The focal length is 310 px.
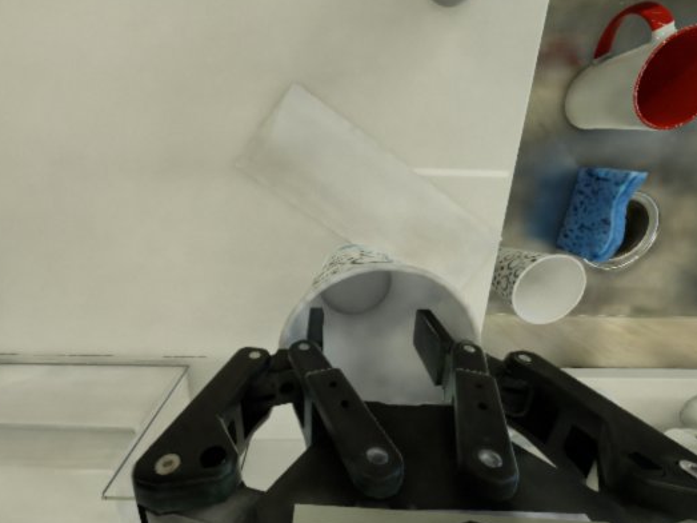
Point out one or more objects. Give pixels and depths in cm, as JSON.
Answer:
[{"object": "blue sponge", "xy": [599, 234], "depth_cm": 44.5}, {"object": "mug", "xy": [672, 84], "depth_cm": 40.0}, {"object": "paper cup", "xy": [557, 290], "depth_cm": 43.4}, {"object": "white paper towel", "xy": [329, 167], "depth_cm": 27.9}]

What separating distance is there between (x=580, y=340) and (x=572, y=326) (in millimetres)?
49

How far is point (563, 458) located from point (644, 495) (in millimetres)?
31

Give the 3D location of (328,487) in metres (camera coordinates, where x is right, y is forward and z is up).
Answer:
(-0.005, 0.067, -0.051)

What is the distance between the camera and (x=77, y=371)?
28.7 centimetres

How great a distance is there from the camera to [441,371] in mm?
135

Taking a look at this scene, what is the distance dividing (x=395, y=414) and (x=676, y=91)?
510mm

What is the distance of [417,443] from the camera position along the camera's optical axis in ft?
0.268

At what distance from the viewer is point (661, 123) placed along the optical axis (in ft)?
1.261

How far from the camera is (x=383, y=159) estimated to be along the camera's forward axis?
283mm

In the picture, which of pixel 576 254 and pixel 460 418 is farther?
pixel 576 254

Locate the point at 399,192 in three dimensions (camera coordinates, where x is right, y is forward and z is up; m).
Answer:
(0.041, 0.292, 0.060)

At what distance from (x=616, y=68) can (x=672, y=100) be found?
7.8 centimetres

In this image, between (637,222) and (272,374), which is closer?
(272,374)

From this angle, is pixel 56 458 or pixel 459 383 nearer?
pixel 459 383

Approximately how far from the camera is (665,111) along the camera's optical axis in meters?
0.397

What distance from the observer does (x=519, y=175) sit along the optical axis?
47.4 cm

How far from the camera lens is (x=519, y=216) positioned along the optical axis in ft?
1.612
